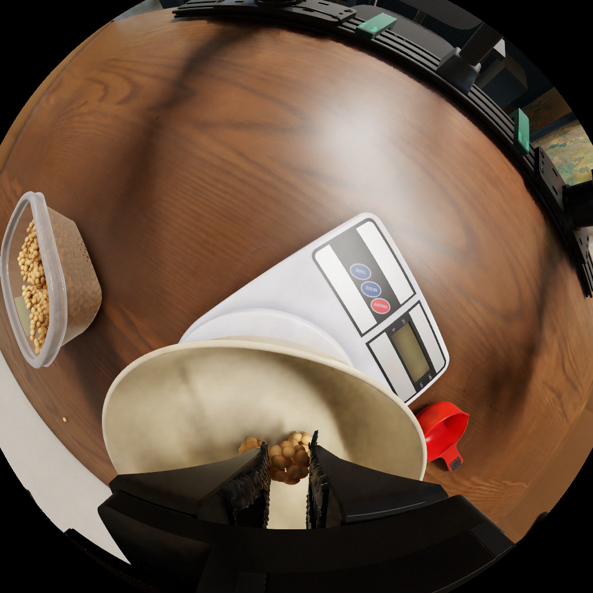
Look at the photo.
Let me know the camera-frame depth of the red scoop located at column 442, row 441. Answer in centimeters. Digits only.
17.1
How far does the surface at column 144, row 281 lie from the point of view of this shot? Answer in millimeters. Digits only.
171
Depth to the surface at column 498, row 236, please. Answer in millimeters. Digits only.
170
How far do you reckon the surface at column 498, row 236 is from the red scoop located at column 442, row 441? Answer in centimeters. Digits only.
22.4
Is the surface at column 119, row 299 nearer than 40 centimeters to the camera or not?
yes
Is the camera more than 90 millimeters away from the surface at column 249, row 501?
no
